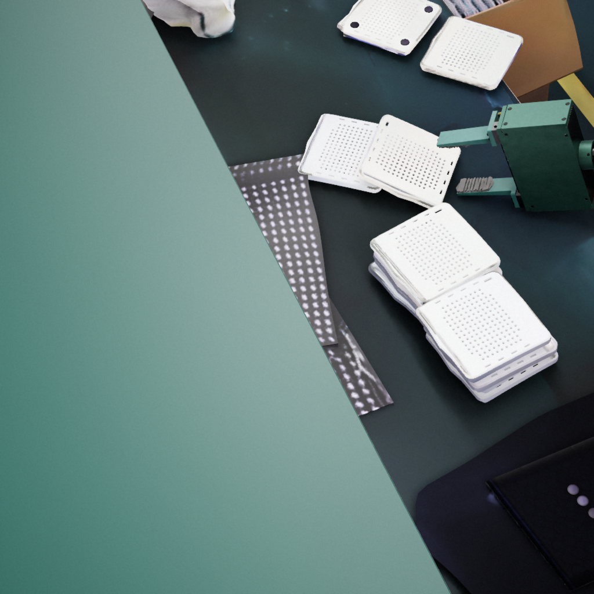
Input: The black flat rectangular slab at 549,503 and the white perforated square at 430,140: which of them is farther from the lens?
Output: The more distant is the white perforated square.
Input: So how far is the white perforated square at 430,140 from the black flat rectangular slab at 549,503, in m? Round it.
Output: Straight line: 0.5 m.
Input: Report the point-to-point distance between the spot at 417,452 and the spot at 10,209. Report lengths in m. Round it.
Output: That's roughly 0.7 m.
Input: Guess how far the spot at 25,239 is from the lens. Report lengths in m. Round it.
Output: It's roughly 0.9 m from the lens.
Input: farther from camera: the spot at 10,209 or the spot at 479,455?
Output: The spot at 479,455 is further away.
